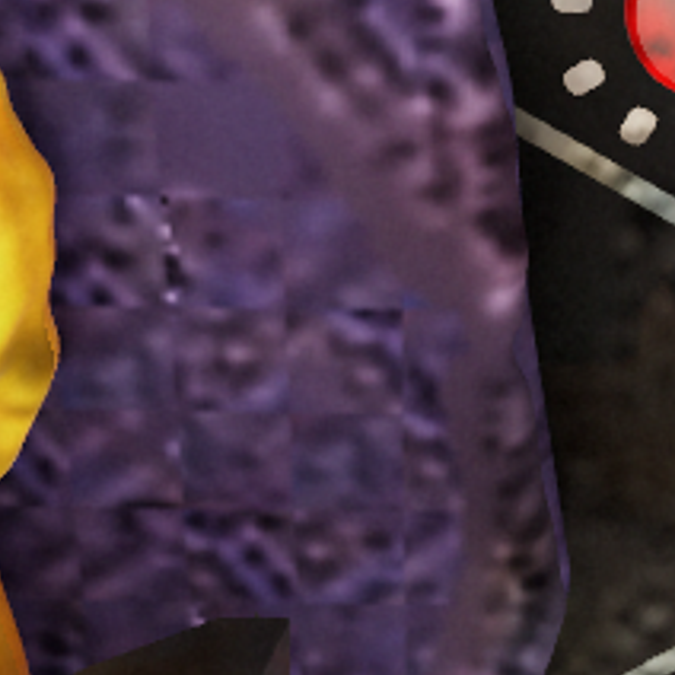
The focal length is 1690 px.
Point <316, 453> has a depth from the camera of 11.7 cm.
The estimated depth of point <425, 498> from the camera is 11.8 cm.
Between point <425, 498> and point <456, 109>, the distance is 2.8 cm.
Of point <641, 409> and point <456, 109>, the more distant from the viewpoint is point <641, 409>.
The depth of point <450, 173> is 10.7 cm.
